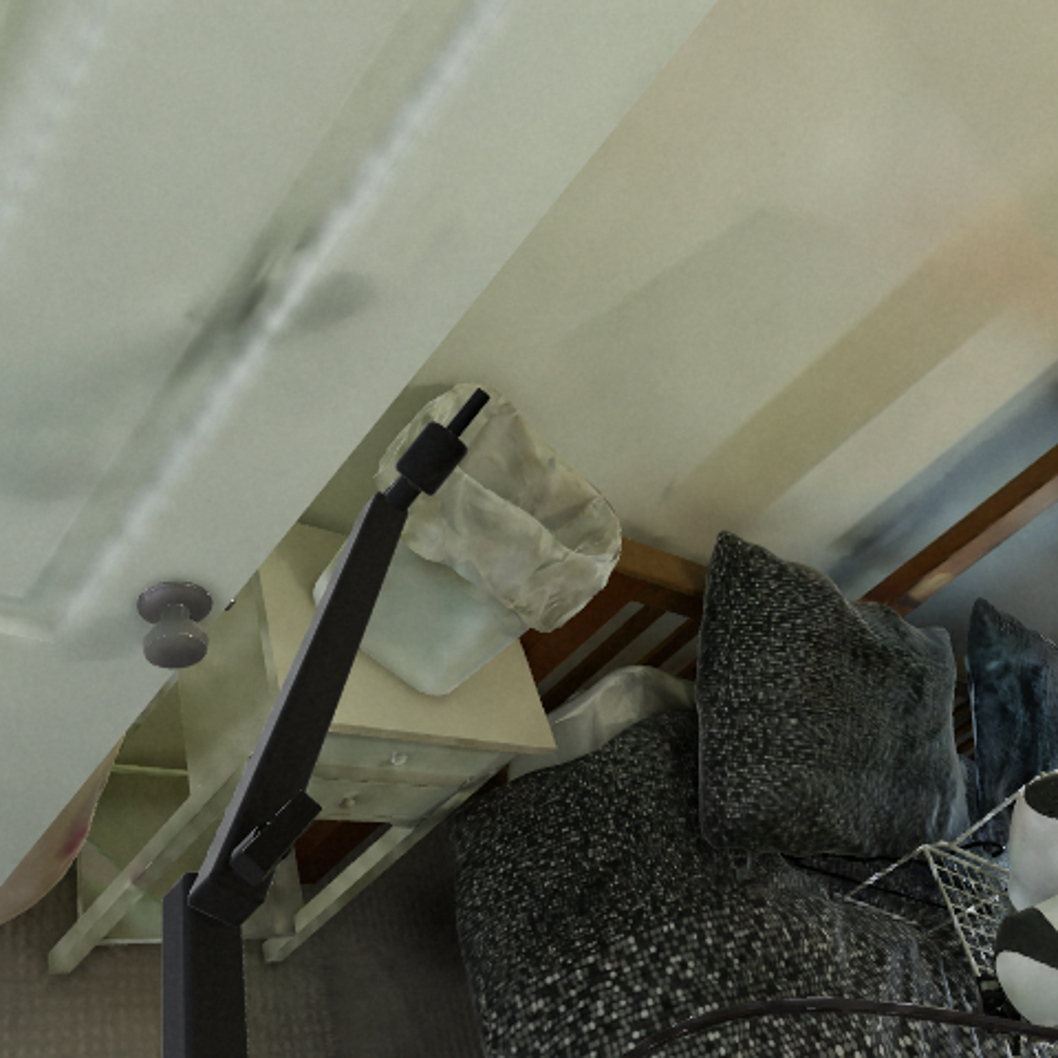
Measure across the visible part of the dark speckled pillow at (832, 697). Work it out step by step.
Physical size ≈ 37.5 cm
Endpoints: (832, 580), (832, 853)
Size in pixels = 853 − 580 = 273 px
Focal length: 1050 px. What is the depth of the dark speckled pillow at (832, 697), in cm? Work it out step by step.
Depth = focal length × physical size ÷ size in pixels = 1050 × 37.5 ÷ 273 = 144.2 cm
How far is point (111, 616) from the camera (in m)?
0.92
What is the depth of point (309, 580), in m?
1.27
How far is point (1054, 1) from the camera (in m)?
1.11
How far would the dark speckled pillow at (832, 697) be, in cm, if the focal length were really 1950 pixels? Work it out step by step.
Depth = focal length × physical size ÷ size in pixels = 1950 × 37.5 ÷ 273 = 267.9 cm
